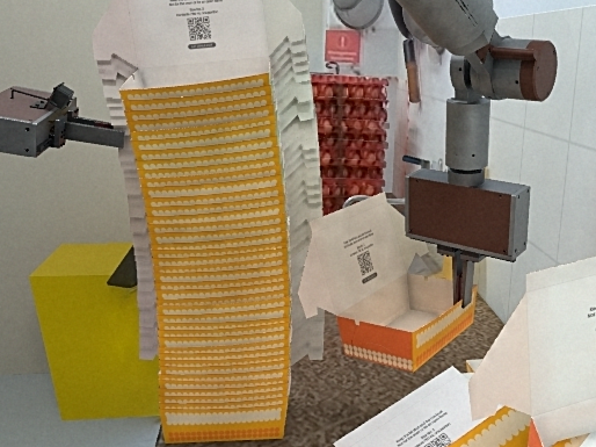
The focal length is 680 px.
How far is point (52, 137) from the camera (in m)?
0.865
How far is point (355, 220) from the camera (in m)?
0.911
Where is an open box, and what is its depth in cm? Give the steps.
Pixel: (357, 287)
Endpoints: (311, 221), (440, 350)
Span in pixels = √((440 − 311)² + (350 − 221)²) = 182 px
Physical span ≈ 22.8 cm
Distance = focal length × physical span / span in pixels = 680 × 22.8 / 182 = 85.2 cm
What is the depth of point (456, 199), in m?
0.829
